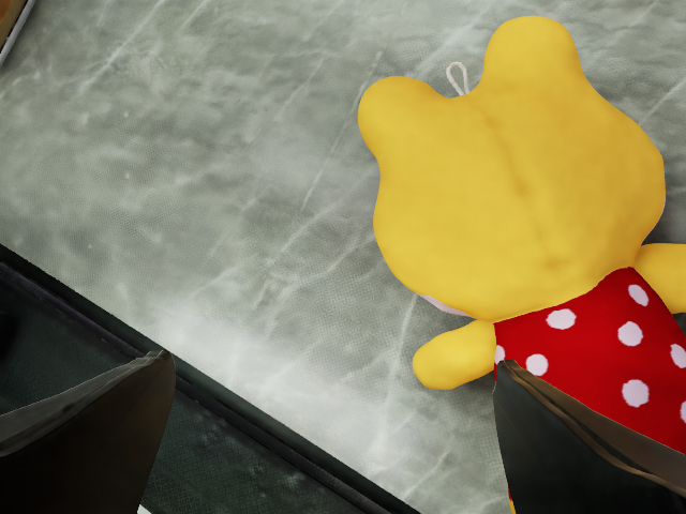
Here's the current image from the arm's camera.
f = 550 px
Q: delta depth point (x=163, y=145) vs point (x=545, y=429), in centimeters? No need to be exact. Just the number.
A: 25
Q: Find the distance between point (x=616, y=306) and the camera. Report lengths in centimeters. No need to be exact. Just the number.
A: 19
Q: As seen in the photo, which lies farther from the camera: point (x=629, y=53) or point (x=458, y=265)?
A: point (x=629, y=53)
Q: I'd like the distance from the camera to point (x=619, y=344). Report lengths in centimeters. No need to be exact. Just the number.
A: 19
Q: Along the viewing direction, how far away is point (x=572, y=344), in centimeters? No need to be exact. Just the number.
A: 19
